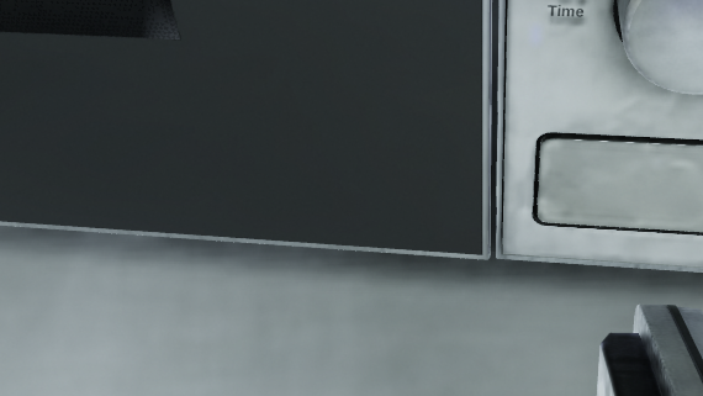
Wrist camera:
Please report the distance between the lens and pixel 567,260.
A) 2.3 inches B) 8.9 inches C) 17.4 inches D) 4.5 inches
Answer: B
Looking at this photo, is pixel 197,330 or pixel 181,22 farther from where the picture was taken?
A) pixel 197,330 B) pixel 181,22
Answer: A
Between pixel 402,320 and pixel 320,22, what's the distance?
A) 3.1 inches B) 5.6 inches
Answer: A
